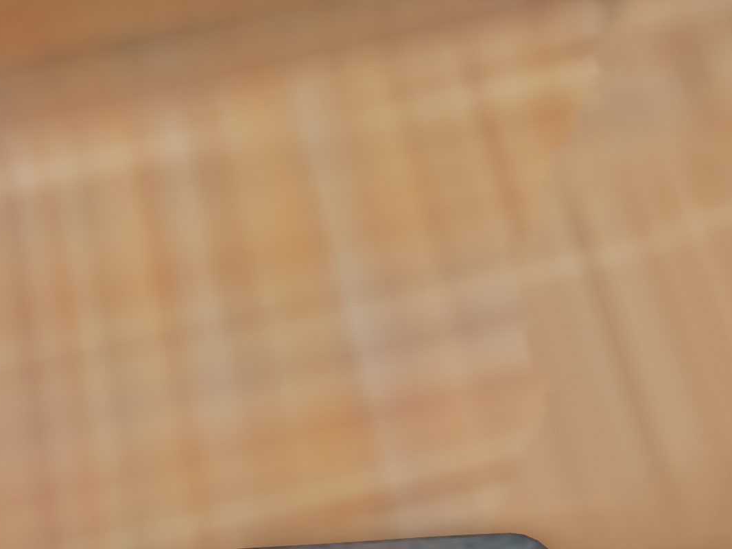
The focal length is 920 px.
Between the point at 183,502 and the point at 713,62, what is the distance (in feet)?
0.47

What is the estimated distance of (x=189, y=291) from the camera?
0.18 m

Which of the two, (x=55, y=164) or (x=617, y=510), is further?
(x=55, y=164)

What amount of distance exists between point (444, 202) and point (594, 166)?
0.105ft

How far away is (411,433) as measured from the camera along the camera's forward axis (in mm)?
173

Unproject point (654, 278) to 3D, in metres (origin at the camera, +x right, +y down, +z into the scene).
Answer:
(0.057, 0.001, 0.183)

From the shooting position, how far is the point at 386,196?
188 millimetres

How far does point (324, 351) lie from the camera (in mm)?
178

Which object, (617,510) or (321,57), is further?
(321,57)

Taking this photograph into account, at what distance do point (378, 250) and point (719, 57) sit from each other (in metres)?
0.09

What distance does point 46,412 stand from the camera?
174 millimetres

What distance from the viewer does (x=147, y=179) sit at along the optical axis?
0.19 m

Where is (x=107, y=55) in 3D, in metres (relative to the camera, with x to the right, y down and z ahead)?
(-0.051, -0.044, 0.181)

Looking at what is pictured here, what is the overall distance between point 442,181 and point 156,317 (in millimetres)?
64

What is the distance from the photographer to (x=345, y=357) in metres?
0.18

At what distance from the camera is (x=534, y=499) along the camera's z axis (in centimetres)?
16.9

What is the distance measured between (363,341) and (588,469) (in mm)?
48

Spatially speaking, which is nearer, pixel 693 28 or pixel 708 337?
pixel 708 337

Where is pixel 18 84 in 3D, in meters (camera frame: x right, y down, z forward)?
(-0.069, -0.038, 0.182)

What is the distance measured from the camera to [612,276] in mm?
183

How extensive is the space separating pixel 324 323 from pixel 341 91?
51 mm
